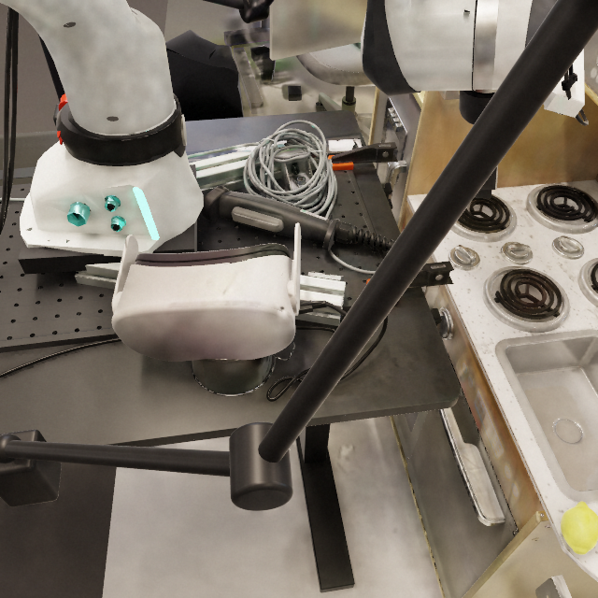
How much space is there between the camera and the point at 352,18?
3.443 ft

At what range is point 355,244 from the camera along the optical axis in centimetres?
77.2

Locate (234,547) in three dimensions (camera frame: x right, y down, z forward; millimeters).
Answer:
(-135, 517, 1193)

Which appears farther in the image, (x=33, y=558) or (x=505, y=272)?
(x=33, y=558)

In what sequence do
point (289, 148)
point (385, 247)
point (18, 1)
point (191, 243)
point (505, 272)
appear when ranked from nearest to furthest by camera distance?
point (18, 1) → point (191, 243) → point (385, 247) → point (289, 148) → point (505, 272)

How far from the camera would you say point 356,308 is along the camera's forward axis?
26.5 cm

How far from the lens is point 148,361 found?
2.155ft

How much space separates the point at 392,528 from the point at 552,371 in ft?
1.748

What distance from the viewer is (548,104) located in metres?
0.635

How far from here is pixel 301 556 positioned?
118.4 cm

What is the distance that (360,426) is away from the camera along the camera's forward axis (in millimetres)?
1385

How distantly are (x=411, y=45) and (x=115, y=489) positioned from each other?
1.110 m

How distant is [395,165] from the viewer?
42.79 inches

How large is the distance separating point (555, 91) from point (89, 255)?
21.98 inches

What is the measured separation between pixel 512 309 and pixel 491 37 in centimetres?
46.6

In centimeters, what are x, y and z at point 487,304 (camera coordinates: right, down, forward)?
(29.7, 0.8, 90.1)

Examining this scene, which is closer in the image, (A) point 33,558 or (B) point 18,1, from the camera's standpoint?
(B) point 18,1
